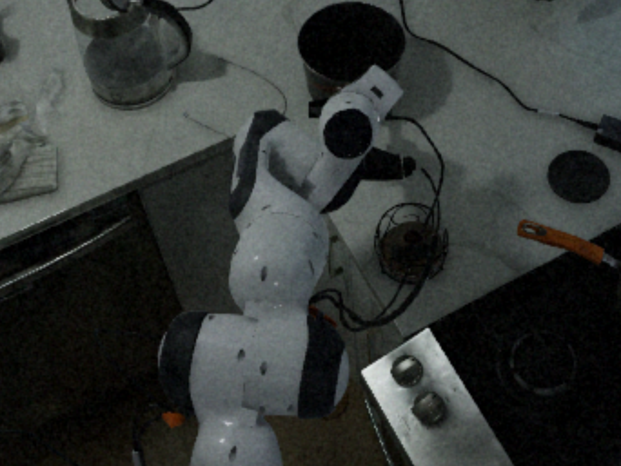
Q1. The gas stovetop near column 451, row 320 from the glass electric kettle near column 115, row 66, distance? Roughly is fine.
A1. 0.7 metres

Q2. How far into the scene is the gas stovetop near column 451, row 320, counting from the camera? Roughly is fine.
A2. 1.8 metres

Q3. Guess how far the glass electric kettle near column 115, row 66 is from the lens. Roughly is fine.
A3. 1.9 metres

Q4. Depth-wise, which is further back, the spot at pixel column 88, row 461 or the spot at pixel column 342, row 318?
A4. the spot at pixel column 88, row 461

